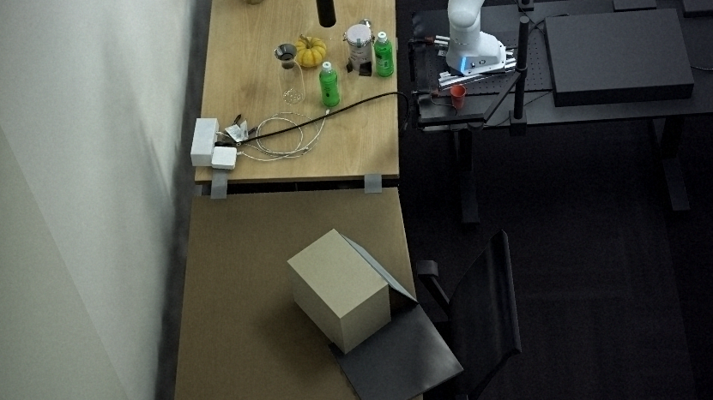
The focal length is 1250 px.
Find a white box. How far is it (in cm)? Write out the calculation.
Position in the image: (203, 158)
Endpoints: (200, 166), (208, 118)
Size in the image = √((208 - 200)² + (166 - 118)²) = 49 px
True size ≈ 18.6 cm
Depth = focal length × true size / size in the image = 1250 × 18.6 / 49 = 474.5 cm
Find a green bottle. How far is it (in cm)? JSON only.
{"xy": [331, 92], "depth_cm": 453.5}
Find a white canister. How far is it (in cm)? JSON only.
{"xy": [356, 60], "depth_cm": 464.9}
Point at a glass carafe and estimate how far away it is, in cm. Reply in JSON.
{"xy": [288, 82], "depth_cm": 452.0}
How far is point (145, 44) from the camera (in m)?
4.228
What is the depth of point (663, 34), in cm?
464.1
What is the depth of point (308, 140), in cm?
453.1
